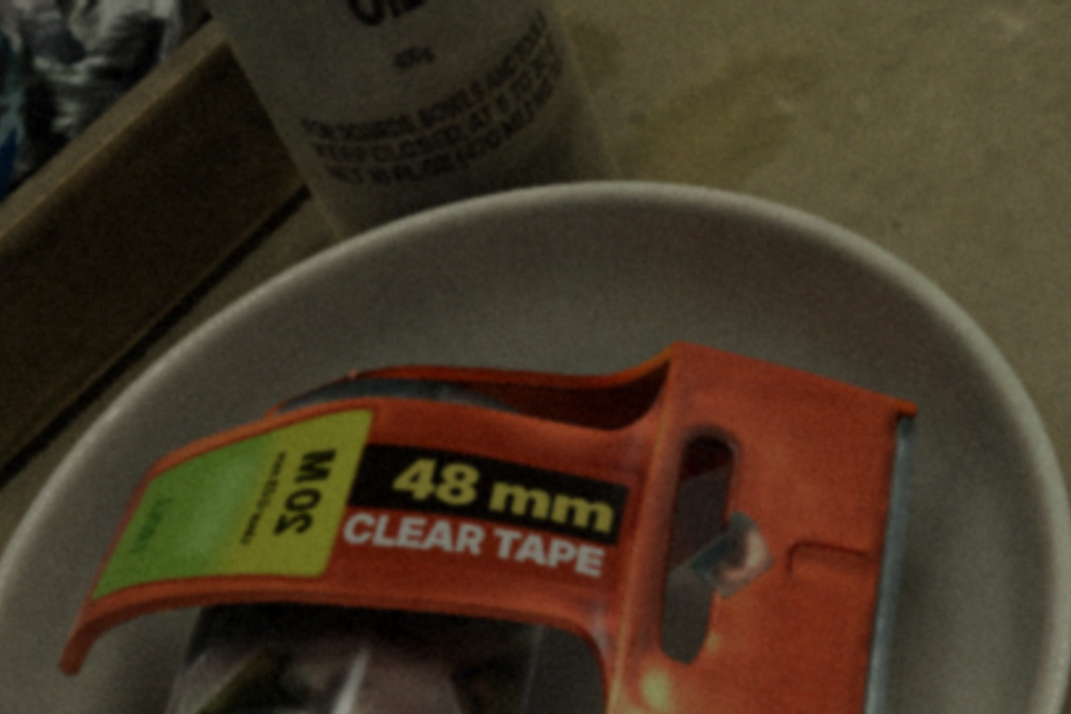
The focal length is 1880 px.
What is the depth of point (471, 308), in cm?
28.1
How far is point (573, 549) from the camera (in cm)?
21.4
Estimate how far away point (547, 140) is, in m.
0.299
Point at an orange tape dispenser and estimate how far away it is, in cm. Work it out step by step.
Location: (578, 612)
Edges: (92, 581), (887, 669)
Span in the image = √((887 − 92)² + (669 − 581)²) = 800 px
Physical span ≈ 9.5 cm
Depth = focal length × physical span / span in the image = 1880 × 9.5 / 800 = 22.3 cm
